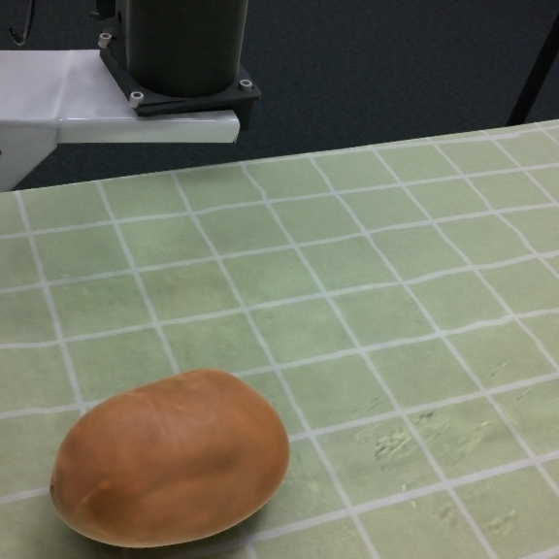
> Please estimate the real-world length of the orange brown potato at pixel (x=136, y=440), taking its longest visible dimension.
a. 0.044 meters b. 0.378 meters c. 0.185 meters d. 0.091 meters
d.
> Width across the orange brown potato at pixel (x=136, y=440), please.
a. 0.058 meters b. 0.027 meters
a.
